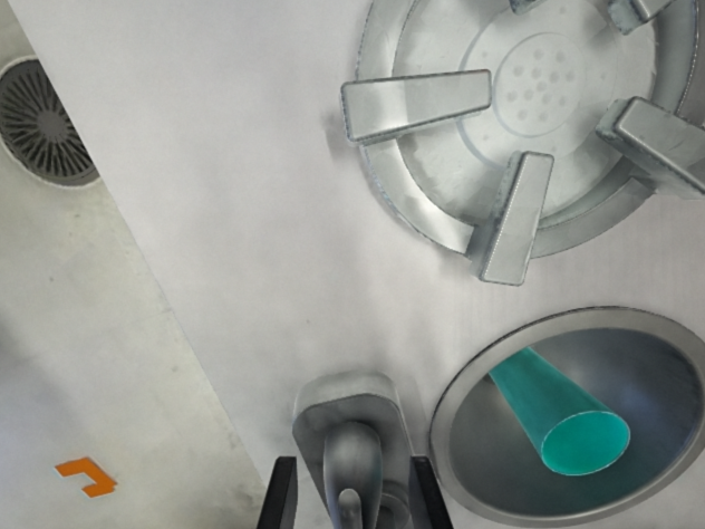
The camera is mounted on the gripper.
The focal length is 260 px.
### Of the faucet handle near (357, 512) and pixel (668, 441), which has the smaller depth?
faucet handle near (357, 512)

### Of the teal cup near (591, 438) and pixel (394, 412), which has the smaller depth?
pixel (394, 412)

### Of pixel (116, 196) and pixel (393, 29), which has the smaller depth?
pixel (393, 29)

